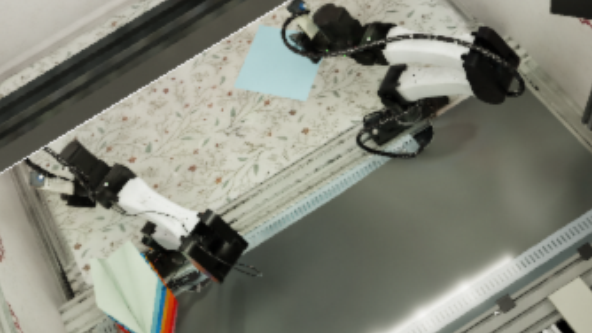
the spot at 123,6 or the spot at 394,73 in front	the spot at 394,73
distance the mint paper plane located at 110,277 to the spot at 374,55	0.71 meters
the mint paper plane located at 110,277 depth (from camera)	1.50 meters
closer to camera (the spot at 16,195 vs the spot at 305,9)	the spot at 305,9
